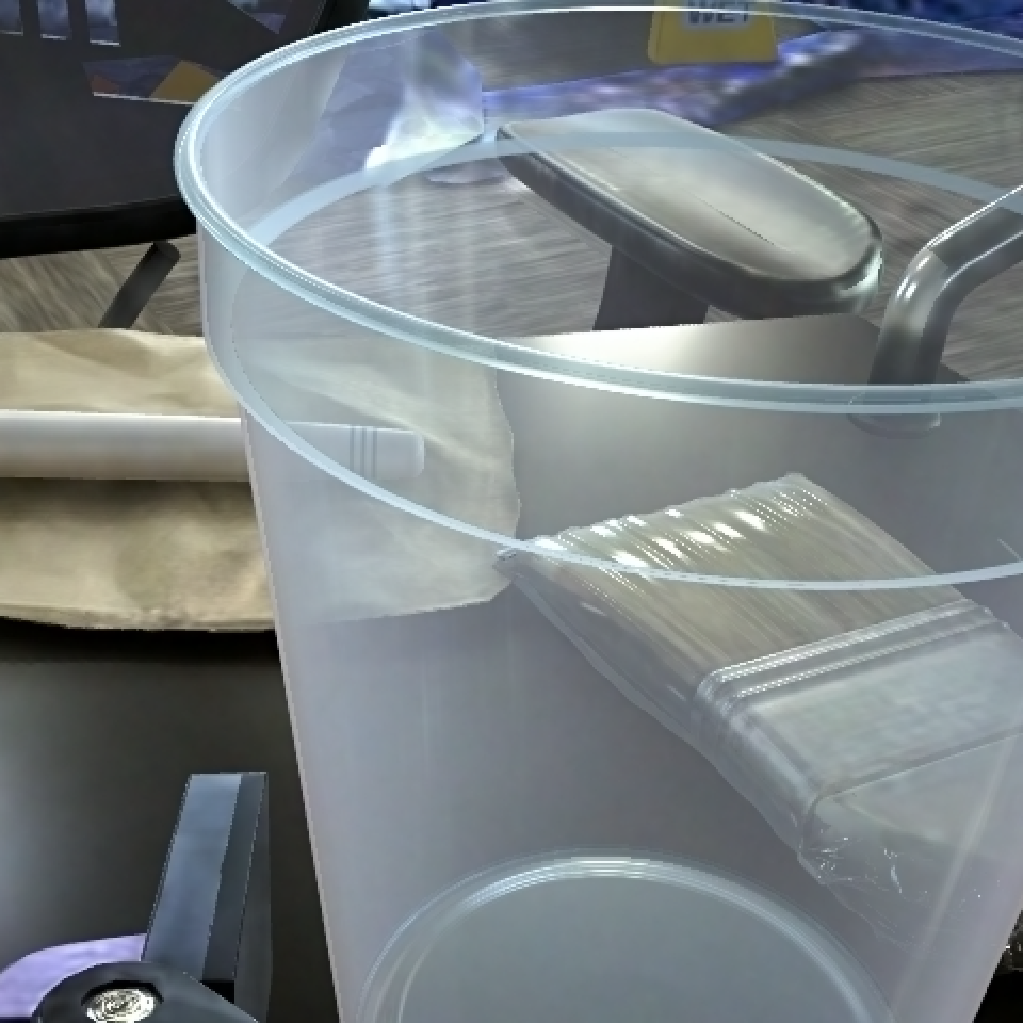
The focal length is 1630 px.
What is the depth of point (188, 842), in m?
0.138
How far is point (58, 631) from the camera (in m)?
0.263
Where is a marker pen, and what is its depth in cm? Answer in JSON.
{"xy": [158, 448], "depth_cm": 28.9}
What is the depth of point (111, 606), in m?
0.263
